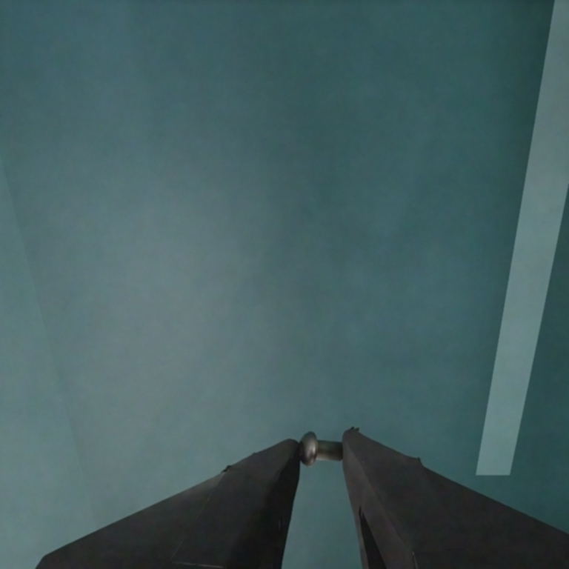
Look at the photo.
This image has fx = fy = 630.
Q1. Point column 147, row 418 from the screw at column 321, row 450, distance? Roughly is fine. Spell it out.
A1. Three inches

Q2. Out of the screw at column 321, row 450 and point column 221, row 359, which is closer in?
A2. The screw at column 321, row 450

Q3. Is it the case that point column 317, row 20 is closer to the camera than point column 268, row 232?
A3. Yep

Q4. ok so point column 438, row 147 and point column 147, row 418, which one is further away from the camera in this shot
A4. Point column 147, row 418

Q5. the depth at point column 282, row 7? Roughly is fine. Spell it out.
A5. Six inches

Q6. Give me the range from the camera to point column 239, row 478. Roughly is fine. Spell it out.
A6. Five inches

